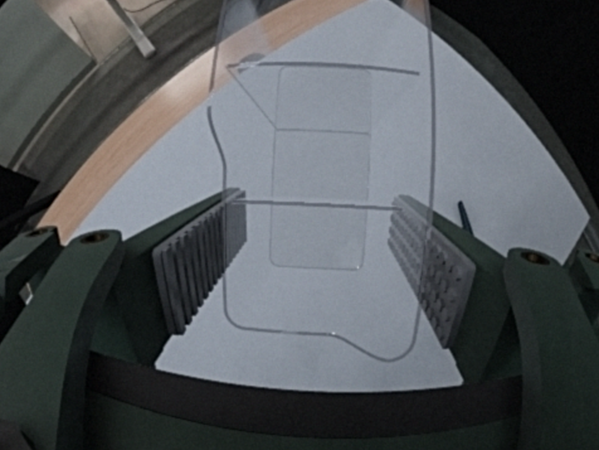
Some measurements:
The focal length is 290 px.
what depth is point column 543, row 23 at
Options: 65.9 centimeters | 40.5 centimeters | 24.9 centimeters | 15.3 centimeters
65.9 centimeters
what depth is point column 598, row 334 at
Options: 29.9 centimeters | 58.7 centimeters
29.9 centimeters
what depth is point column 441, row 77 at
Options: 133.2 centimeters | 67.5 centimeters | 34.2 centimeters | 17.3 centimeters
34.2 centimeters
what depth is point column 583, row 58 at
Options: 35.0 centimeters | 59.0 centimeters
59.0 centimeters
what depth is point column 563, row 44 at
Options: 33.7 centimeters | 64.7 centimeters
64.7 centimeters
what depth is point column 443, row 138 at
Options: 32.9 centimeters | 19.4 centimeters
32.9 centimeters
